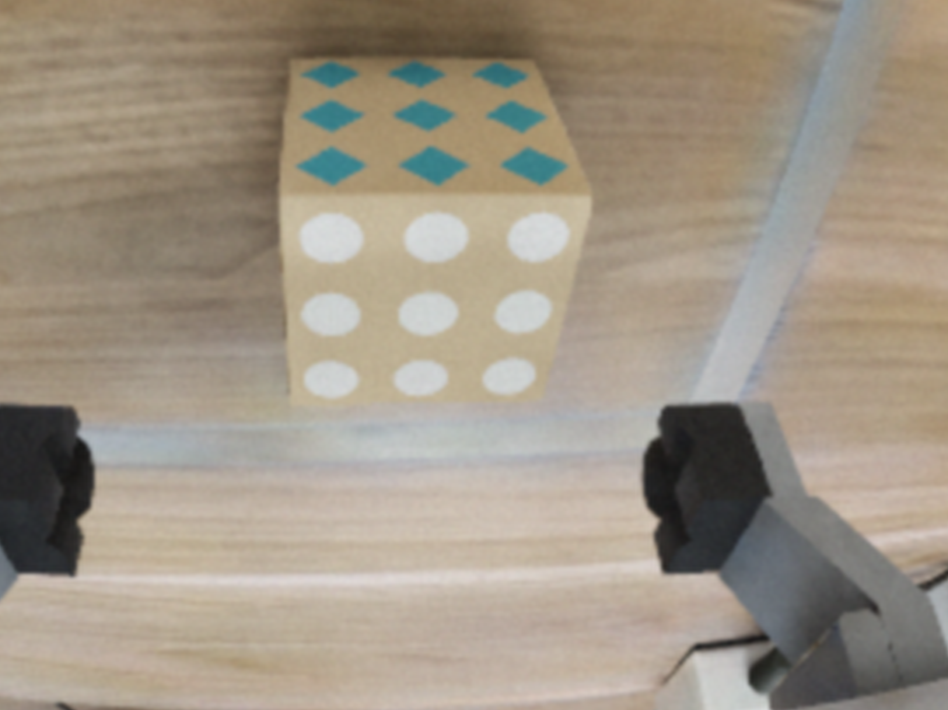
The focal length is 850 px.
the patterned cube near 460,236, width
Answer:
Looks like 5.5 cm.
